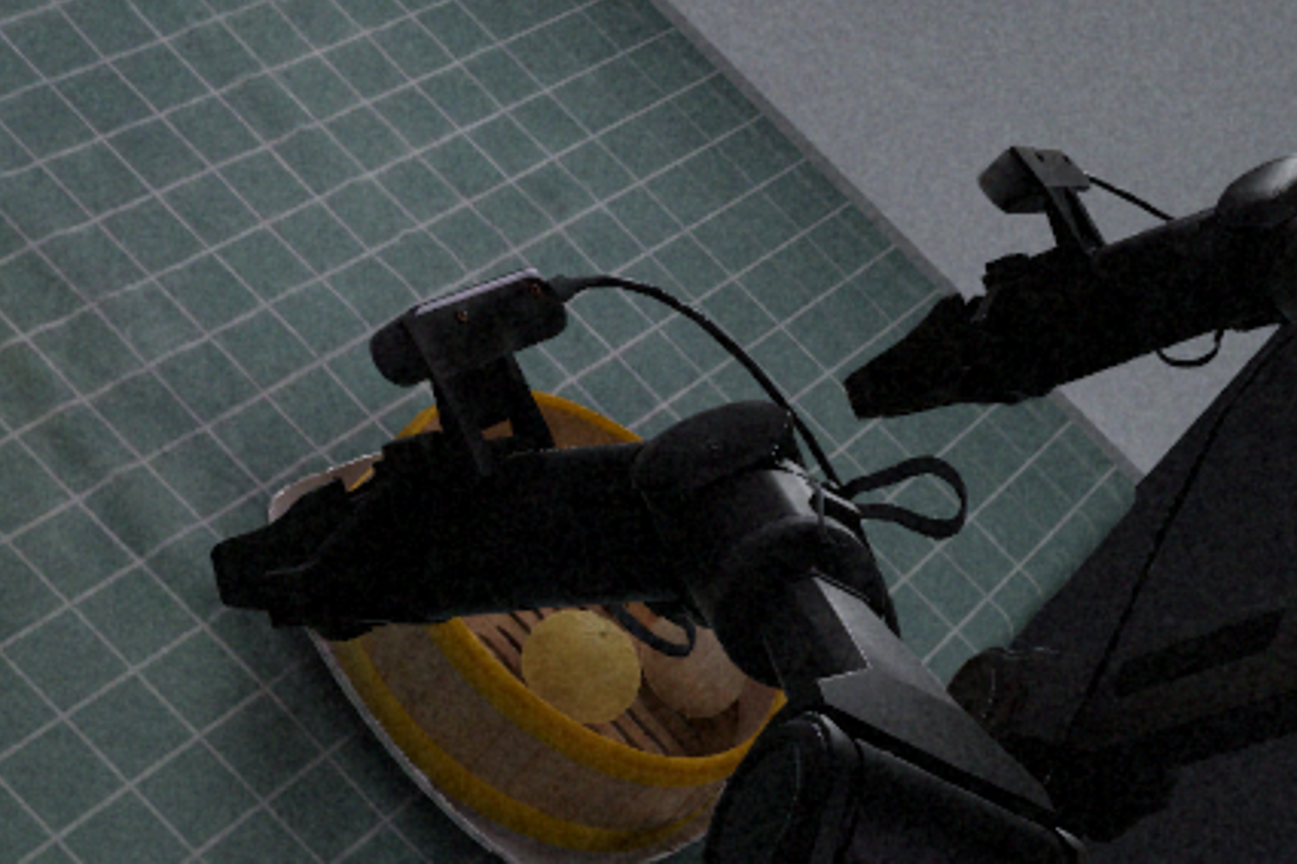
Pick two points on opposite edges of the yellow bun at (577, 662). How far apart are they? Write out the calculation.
Physical size ≈ 5.4 cm
Opposite edges: (531, 634), (634, 696)
Size in the image = √((634 - 531)² + (696 - 634)²) = 120 px
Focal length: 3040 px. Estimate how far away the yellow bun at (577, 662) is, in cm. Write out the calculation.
Distance = focal length · physical size / size in the image = 3040 · 5.4 / 120 = 136.8 cm
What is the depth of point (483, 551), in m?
1.09
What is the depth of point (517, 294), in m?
1.14
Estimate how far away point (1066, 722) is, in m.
1.35
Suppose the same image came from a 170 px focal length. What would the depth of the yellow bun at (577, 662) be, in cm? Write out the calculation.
Distance = focal length · physical size / size in the image = 170 · 5.4 / 120 = 7.7 cm
